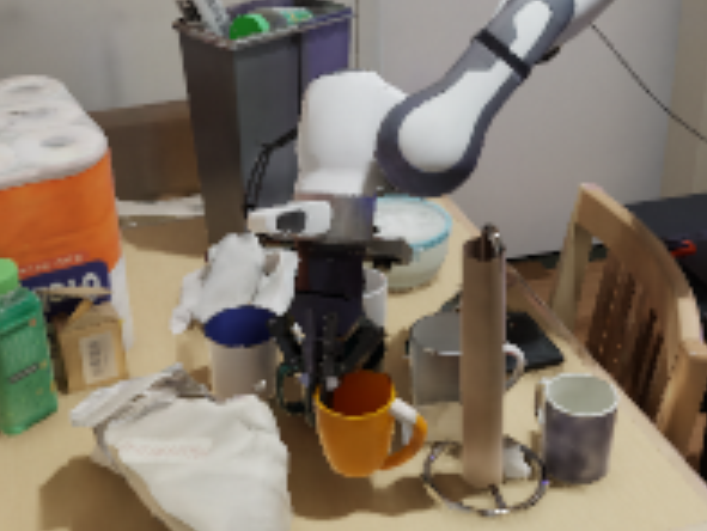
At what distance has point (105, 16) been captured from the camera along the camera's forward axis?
2.345 metres

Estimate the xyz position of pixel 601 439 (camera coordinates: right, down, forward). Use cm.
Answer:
(25.9, 18.2, 117.4)

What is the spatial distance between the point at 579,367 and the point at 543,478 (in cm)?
23.5

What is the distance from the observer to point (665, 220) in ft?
5.674

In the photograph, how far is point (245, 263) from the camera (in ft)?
4.876

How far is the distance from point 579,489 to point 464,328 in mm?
239

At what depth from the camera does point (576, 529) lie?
3.751 feet

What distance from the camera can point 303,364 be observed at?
1.162m

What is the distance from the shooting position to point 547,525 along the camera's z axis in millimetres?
1148

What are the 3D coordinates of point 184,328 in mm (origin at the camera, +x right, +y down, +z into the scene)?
(-229, 84, 1483)

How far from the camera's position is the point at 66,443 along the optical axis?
1275 millimetres

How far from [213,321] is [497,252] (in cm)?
43.7

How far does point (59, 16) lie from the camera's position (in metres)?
2.316
